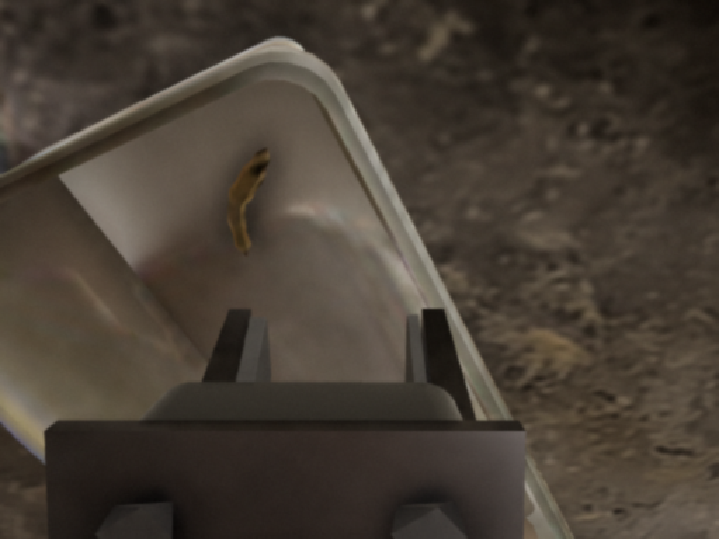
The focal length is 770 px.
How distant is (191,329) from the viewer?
0.972ft

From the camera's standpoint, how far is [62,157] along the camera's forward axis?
172 mm

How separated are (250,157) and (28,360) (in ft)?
0.304

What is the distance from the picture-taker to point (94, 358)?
0.255m

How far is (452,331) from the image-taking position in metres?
0.205

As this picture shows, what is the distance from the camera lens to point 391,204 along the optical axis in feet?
0.595

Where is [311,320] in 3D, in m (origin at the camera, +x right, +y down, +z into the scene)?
(-0.019, 0.020, 0.295)

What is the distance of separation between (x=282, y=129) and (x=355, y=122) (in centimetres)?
8.4

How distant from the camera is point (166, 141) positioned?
0.250m

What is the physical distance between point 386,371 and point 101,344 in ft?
0.366

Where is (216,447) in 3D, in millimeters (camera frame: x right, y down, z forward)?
(-8, 10, 43)

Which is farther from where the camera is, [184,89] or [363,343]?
[363,343]

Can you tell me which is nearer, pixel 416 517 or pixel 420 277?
pixel 416 517

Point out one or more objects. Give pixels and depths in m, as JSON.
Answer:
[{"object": "short yellow-brown scrap", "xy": [235, 216], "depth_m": 0.259}]

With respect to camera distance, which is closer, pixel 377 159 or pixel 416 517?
pixel 416 517

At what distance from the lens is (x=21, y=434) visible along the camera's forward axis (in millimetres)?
224

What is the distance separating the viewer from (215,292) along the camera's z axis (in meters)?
0.286

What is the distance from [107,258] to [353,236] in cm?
8.7
